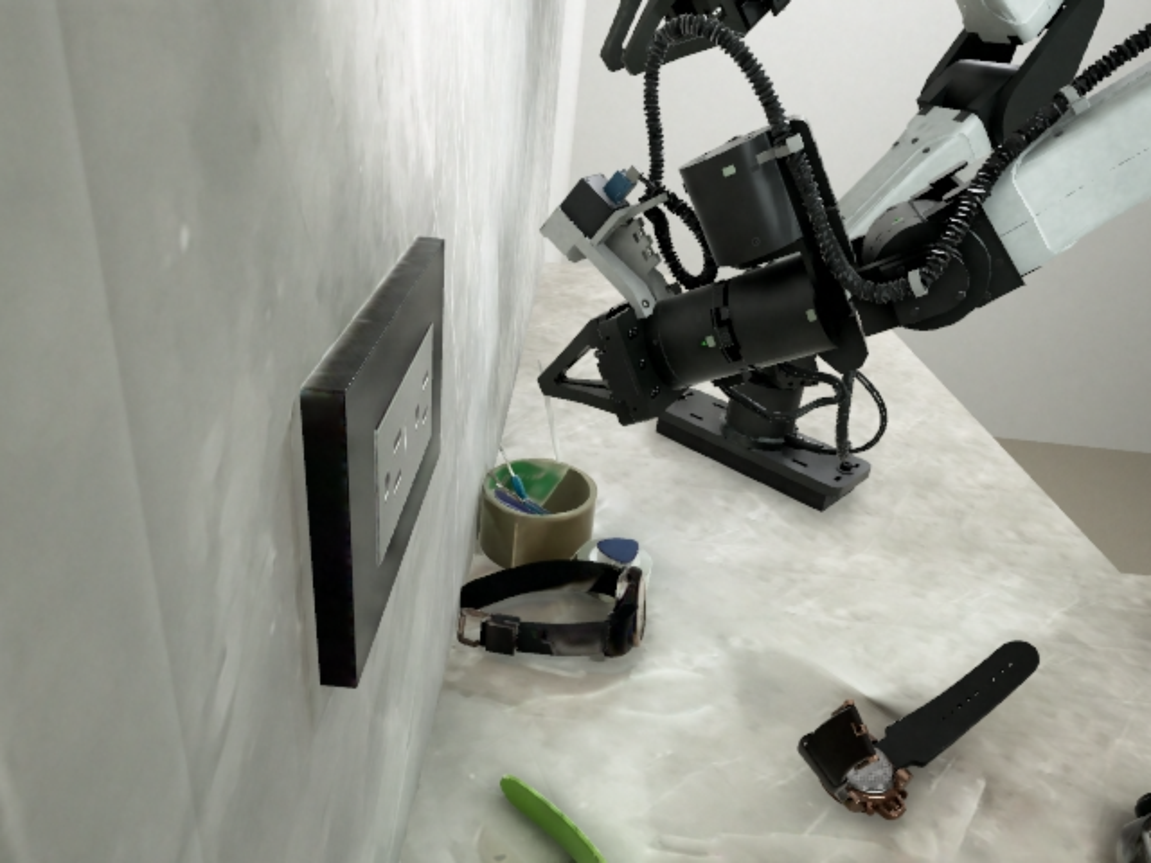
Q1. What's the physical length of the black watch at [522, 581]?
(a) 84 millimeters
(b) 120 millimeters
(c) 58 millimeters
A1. (b)

